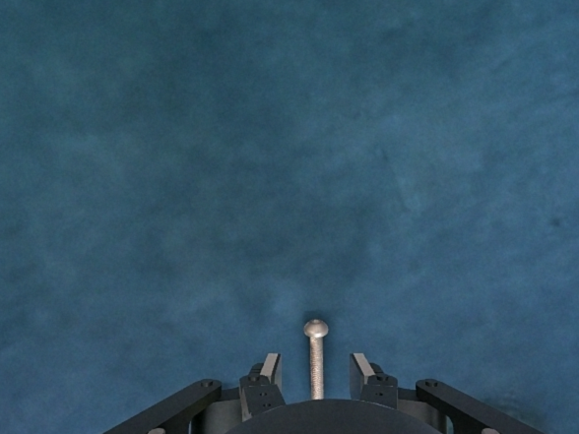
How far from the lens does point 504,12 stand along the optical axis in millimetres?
212

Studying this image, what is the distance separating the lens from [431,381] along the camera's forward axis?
0.485 feet

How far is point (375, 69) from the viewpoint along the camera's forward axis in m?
0.22

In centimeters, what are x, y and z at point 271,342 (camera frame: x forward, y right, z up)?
(24.5, -1.1, -8.1)

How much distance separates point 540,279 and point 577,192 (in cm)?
5.8

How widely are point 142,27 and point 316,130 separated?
118 millimetres

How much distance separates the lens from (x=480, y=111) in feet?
0.72

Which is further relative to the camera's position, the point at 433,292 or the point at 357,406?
the point at 433,292

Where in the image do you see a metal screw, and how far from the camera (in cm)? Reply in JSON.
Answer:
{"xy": [315, 332], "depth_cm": 22.6}

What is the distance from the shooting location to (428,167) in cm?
22.5

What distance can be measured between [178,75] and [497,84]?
7.41 inches

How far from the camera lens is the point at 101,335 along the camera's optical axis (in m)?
0.25

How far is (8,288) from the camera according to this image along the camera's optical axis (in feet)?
0.82

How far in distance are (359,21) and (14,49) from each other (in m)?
0.20

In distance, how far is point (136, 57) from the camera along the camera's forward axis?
227mm

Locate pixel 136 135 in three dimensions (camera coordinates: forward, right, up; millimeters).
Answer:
(233, -92, 49)

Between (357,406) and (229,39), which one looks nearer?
(357,406)
